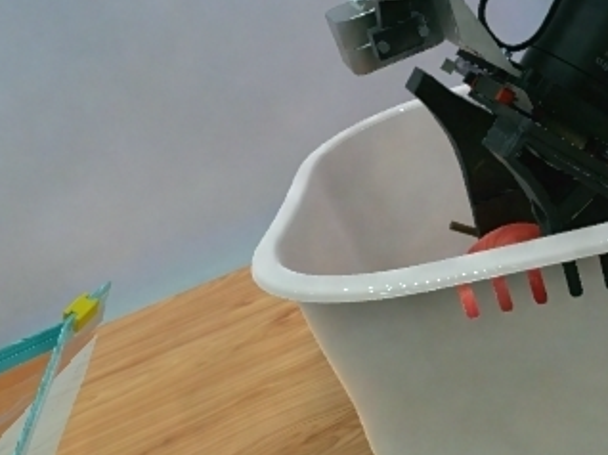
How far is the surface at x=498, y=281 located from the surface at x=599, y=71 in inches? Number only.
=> 4
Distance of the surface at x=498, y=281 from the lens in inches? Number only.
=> 14
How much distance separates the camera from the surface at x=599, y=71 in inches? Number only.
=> 12
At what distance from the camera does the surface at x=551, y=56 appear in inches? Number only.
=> 13
